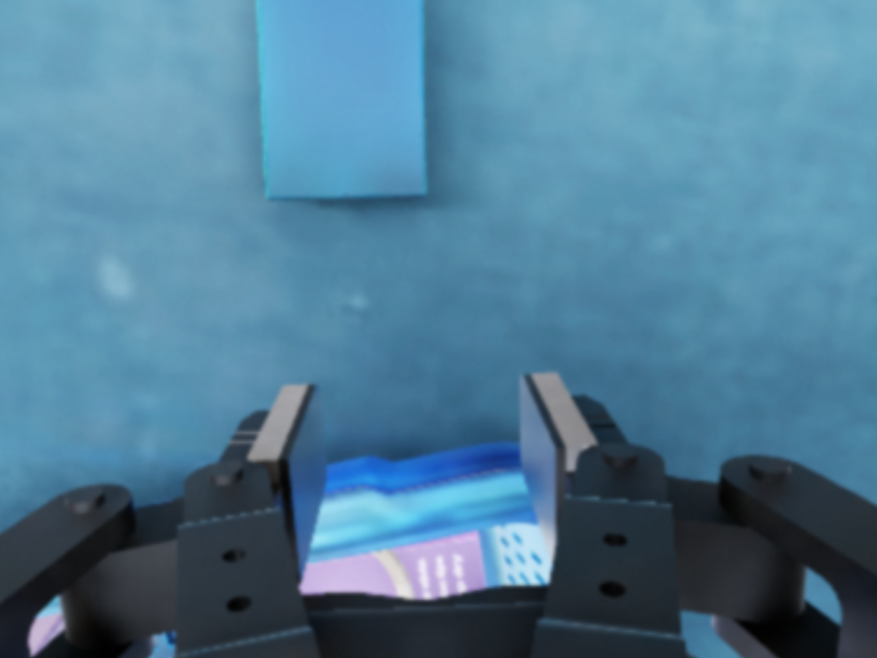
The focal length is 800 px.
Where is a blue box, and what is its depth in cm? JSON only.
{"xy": [360, 66], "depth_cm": 25.6}
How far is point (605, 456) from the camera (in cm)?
11.3
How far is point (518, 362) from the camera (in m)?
0.31
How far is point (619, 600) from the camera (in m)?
0.07
